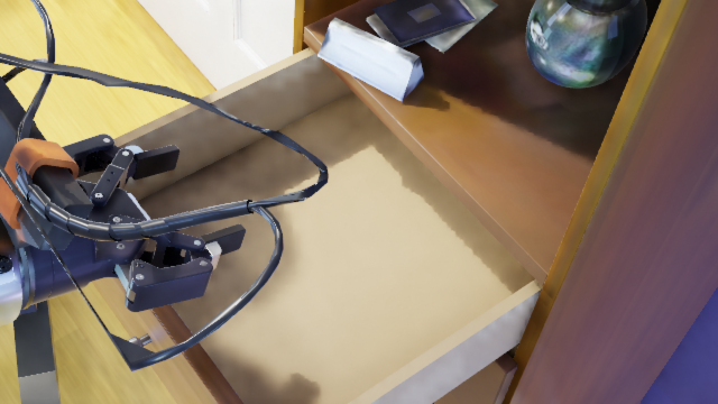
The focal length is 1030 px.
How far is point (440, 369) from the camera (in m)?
0.827
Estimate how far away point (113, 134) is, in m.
2.297
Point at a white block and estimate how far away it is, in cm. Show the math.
Pixel: (344, 44)
Edge pixels: (325, 36), (418, 82)
Span in pixels = sqrt((418 - 325)^2 + (82 - 36)^2) = 104 px
Real span ≈ 9.5 cm
Distance from the camera = focal length * real span / span in pixels = 1030 * 9.5 / 104 = 94.1 cm
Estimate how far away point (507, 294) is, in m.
0.946
